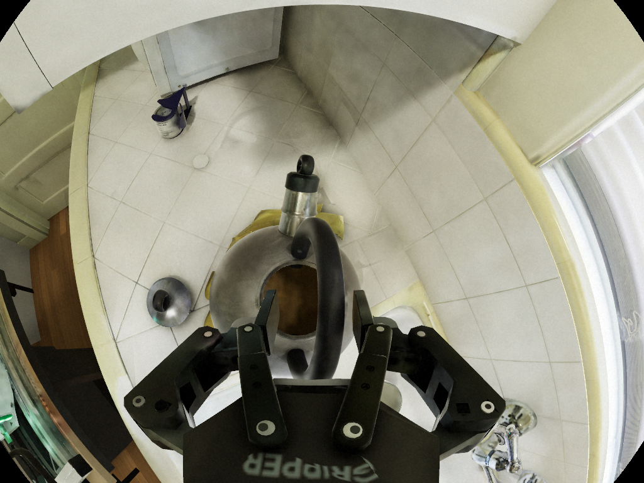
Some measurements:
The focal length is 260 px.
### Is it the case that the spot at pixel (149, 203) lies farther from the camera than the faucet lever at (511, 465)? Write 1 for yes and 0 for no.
1

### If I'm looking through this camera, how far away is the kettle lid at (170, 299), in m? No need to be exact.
approx. 0.32 metres

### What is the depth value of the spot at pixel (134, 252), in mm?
approx. 349 millimetres

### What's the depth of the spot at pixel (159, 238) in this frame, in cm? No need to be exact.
approx. 36 centimetres

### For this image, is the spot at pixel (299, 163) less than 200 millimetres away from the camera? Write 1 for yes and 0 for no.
0

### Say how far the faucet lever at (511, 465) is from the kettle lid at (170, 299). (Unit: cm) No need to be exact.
approx. 51 centimetres

